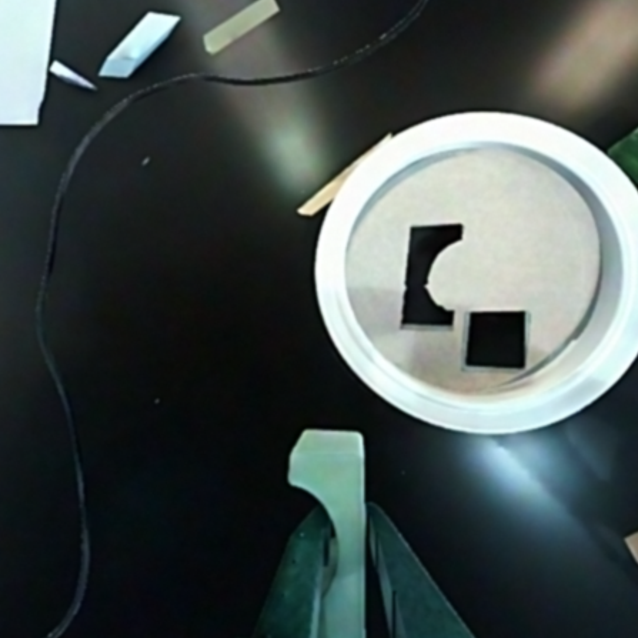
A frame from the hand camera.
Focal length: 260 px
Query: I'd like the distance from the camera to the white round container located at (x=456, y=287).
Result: 0.149 metres.
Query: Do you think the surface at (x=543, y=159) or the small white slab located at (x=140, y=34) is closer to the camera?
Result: The surface at (x=543, y=159).
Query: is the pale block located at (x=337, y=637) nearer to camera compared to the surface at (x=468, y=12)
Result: Yes.
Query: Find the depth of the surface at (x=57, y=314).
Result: 0.234 metres.
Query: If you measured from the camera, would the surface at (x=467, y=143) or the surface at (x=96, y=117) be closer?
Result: The surface at (x=467, y=143).
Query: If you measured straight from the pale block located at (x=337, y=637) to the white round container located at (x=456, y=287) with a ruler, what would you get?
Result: 0.152 metres.
